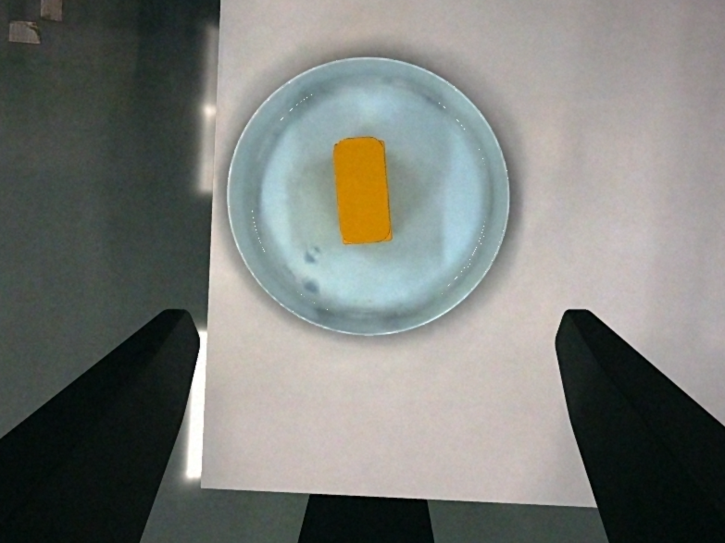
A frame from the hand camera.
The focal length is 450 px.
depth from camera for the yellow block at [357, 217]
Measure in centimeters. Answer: Somewhere near 25.5 cm.
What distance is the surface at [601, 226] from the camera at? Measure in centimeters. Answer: Around 31.0 cm.
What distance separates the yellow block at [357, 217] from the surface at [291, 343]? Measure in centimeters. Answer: Somewhere around 12.1 cm.
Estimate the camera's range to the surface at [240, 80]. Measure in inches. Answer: I'd estimate 12.1 in.
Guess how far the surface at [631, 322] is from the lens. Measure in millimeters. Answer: Somewhere near 318 mm.
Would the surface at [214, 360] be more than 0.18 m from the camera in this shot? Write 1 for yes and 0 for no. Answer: 1
